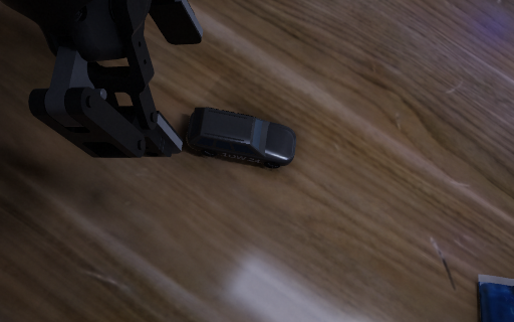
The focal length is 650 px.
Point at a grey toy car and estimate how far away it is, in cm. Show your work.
Pixel: (268, 141)
Edge pixels: (187, 127), (294, 149)
Span in the image = √((294 - 187)² + (149 - 127)²) = 109 px
True span ≈ 7.3 cm
Depth = focal length × true span / span in the image = 650 × 7.3 / 109 = 43.5 cm
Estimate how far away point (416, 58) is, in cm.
50.1
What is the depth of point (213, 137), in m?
0.420
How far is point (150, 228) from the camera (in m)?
0.413
